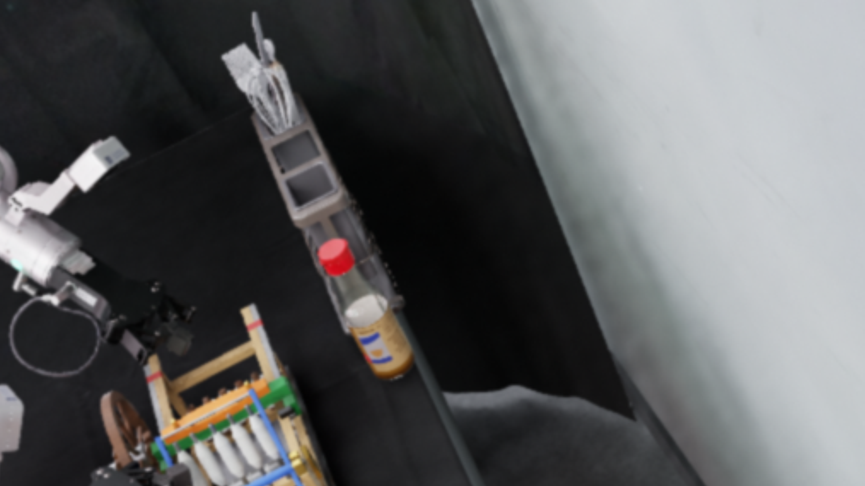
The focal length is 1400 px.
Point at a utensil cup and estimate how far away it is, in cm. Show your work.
Pixel: (321, 178)
Endpoints: (286, 196), (332, 175)
Apparent size = sqrt((332 - 286)^2 + (196 - 175)^2) = 51 px
Physical size ≈ 5.1 cm
Distance from the camera = focal length * physical size / apparent size = 1400 * 5.1 / 51 = 140.0 cm
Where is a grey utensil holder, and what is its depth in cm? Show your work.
Pixel: (331, 203)
Endpoints: (288, 213), (344, 185)
Apparent size = sqrt((344 - 288)^2 + (213 - 185)^2) = 63 px
Physical size ≈ 6.2 cm
Distance from the camera = focal length * physical size / apparent size = 1400 * 6.2 / 63 = 137.8 cm
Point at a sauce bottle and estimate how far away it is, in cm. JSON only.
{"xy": [377, 319], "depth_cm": 138.2}
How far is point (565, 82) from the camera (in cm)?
155.3
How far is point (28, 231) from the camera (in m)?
1.33
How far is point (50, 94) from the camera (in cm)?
203.0
